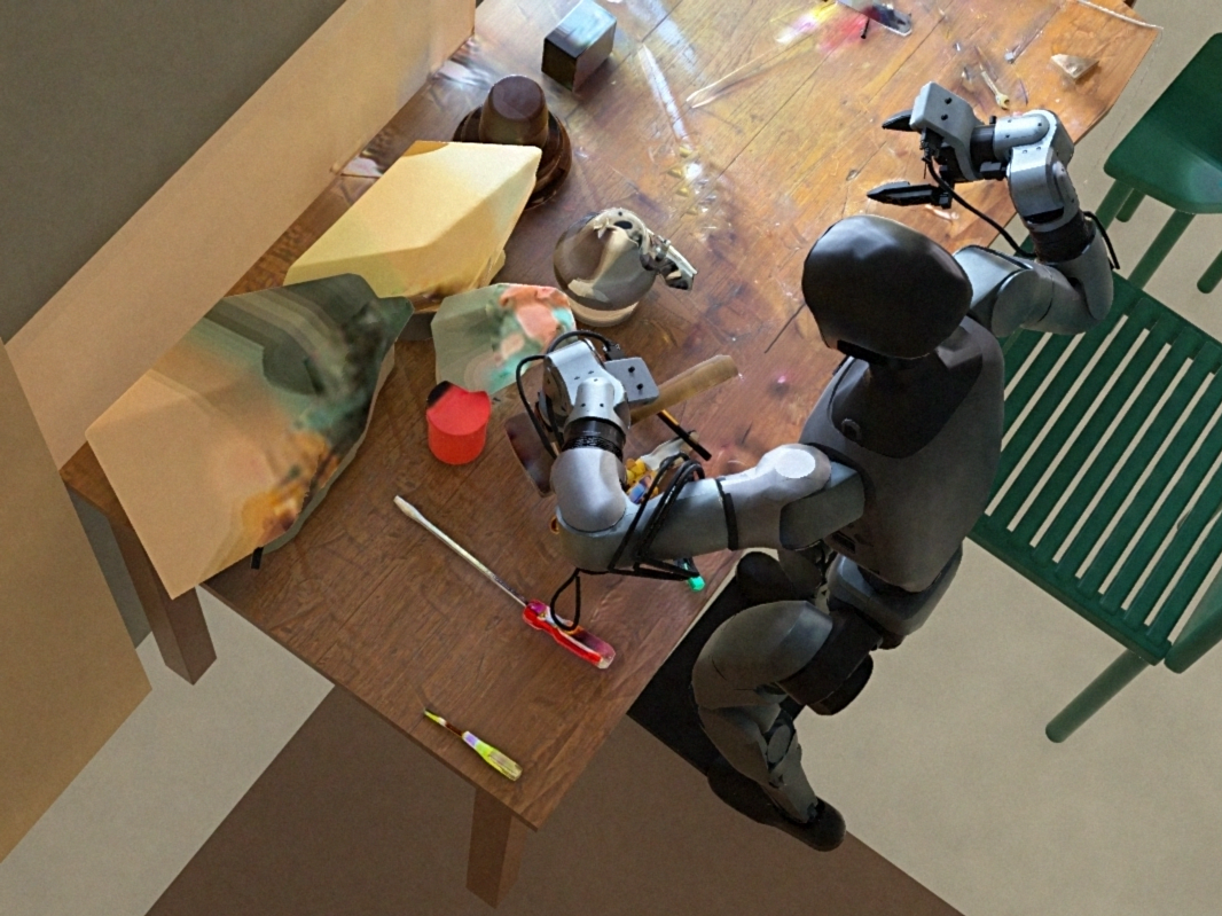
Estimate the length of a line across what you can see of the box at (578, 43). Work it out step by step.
Actual size: about 10.2 cm
Edge pixels: (548, 76), (609, 12)
Size in the image = sqrt((609 - 548)^2 + (76 - 12)^2) = 88 px
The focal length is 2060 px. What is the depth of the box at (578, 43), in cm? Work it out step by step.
Distance = focal length * actual size / size in the image = 2060 * 10.2 / 88 = 238.8 cm
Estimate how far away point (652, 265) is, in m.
2.20
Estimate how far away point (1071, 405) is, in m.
2.63
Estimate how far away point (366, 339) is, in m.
2.10
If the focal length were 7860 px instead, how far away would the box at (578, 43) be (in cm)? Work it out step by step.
Distance = focal length * actual size / size in the image = 7860 * 10.2 / 88 = 911.0 cm
